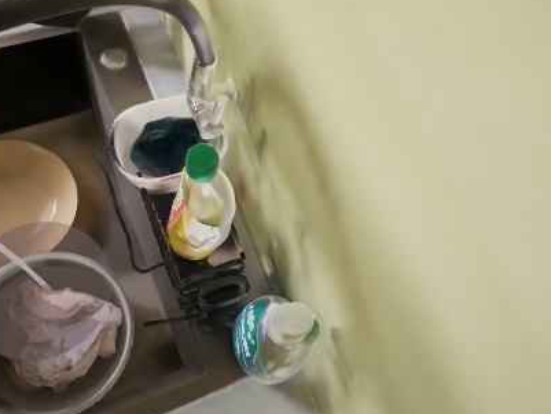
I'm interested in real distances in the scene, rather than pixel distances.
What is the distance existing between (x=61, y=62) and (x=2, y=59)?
93mm

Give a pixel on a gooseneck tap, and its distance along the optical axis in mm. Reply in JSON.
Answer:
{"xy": [208, 92], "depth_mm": 575}

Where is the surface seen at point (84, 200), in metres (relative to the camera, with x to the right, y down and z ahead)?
(-0.365, -0.013, 0.947)

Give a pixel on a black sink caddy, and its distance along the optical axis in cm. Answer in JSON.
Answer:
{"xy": [224, 282], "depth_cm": 68.7}

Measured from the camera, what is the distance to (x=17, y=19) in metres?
0.348

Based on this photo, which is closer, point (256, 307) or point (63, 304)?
point (256, 307)

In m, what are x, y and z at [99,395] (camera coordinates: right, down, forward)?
(-0.265, 0.284, 0.745)

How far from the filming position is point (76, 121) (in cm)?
99.4

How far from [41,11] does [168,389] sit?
0.510 m

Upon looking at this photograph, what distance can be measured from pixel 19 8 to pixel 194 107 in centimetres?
24.9

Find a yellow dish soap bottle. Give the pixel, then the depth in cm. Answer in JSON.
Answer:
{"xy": [199, 229], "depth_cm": 56.6}

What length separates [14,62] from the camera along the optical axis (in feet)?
2.709

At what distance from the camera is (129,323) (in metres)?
0.787

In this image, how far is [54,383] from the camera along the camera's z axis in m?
0.792

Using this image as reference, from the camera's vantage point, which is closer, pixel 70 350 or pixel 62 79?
pixel 70 350

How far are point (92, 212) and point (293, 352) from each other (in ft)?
1.870

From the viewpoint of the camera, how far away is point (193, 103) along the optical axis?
1.903ft

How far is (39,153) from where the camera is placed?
0.927m

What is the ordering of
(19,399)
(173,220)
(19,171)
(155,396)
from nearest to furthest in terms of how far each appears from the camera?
(173,220) < (155,396) < (19,399) < (19,171)

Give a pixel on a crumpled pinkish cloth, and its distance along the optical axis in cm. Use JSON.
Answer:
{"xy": [52, 376], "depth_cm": 79.2}

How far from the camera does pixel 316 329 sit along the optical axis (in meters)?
0.533
